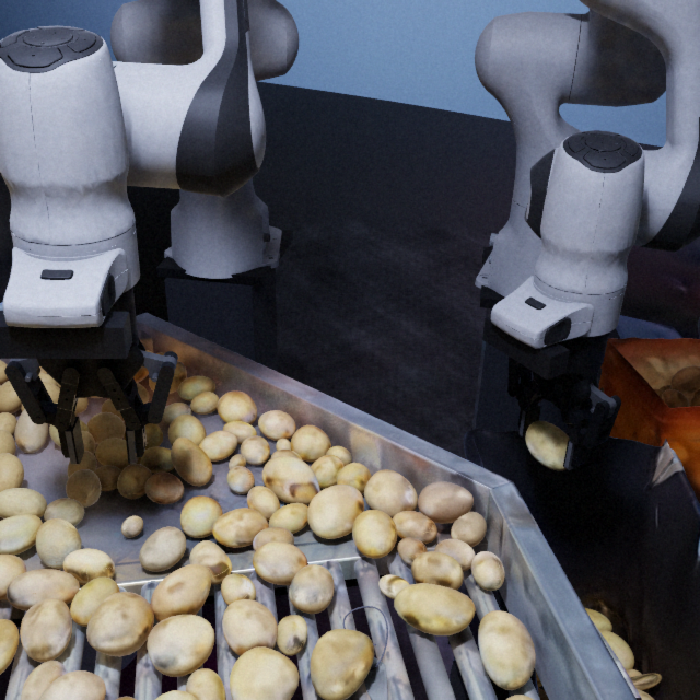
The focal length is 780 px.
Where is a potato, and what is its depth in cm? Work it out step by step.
Location: (304, 591)
Edges: (301, 611), (323, 566)
Apparent size = √((323 − 301)² + (611 − 566)²) = 50 px
Physical size ≈ 4.0 cm
Distance = focal length × physical size ÷ apparent size = 780 × 4.0 ÷ 50 = 62.4 cm
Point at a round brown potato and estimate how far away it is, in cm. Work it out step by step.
Location: (159, 482)
Edges: (144, 488), (183, 488)
Apparent size = 183 − 144 = 39 px
Physical size ≈ 3.7 cm
Distance = focal length × physical size ÷ apparent size = 780 × 3.7 ÷ 39 = 74.0 cm
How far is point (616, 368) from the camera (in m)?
1.316
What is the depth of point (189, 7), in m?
1.040
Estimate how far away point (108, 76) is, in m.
0.524
